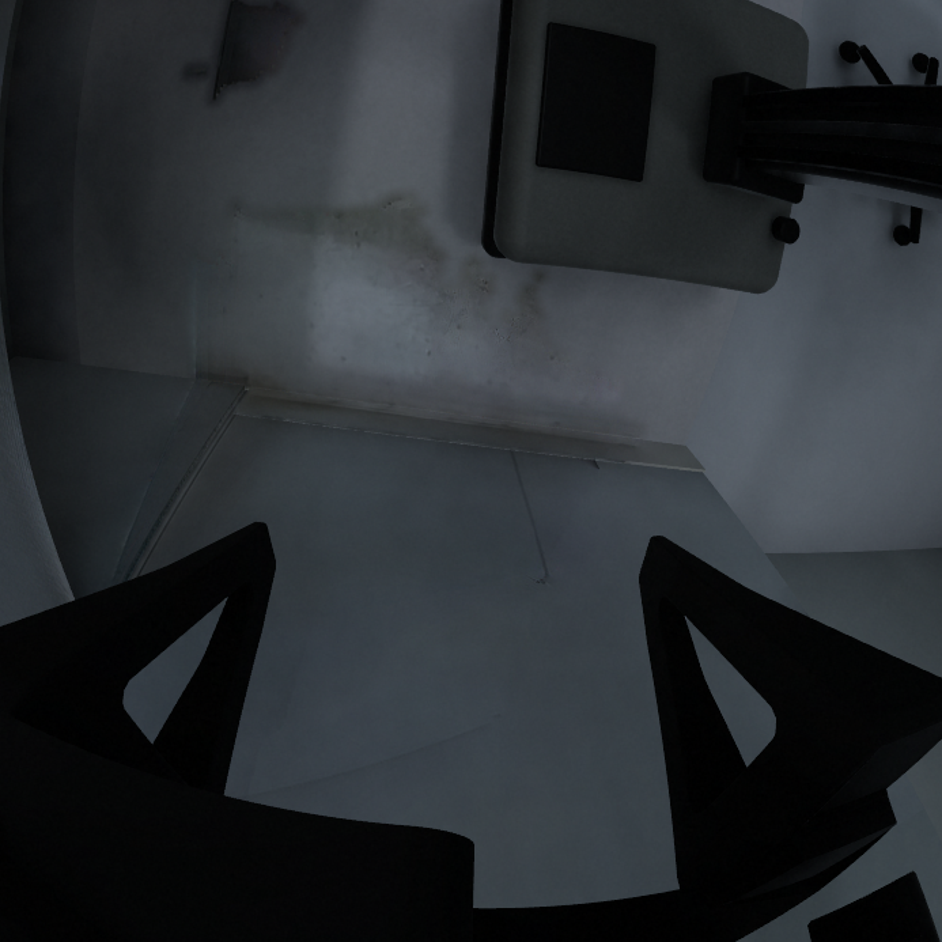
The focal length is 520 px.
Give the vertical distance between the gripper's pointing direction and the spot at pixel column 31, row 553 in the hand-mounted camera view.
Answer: down: 149 mm
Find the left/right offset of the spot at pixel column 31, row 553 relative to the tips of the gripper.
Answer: left: 337 mm
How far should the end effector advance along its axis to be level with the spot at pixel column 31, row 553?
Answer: ~119 mm
